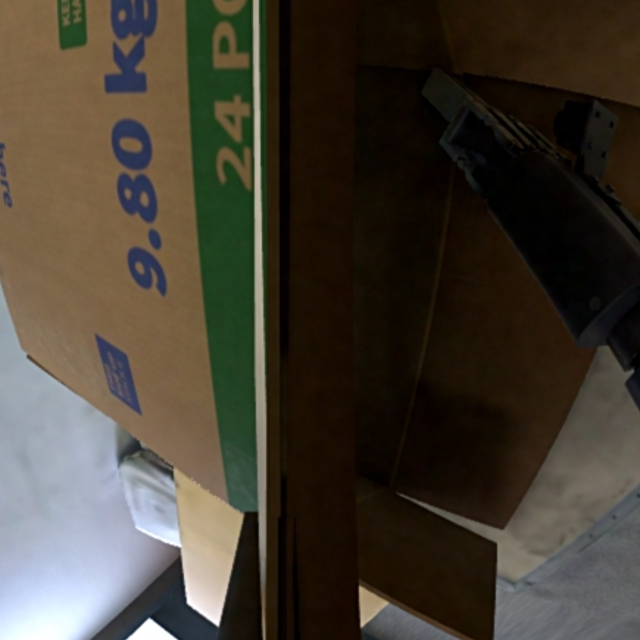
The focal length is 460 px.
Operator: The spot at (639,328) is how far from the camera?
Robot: 15.4 cm, roughly.
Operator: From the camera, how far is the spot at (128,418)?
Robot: The depth is 30.1 cm.
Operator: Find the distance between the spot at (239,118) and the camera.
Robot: The camera is 13.7 cm from the spot at (239,118).
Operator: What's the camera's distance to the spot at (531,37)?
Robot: 21.4 cm from the camera.
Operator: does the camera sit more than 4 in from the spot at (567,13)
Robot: Yes.
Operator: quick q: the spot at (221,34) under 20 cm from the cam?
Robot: Yes.
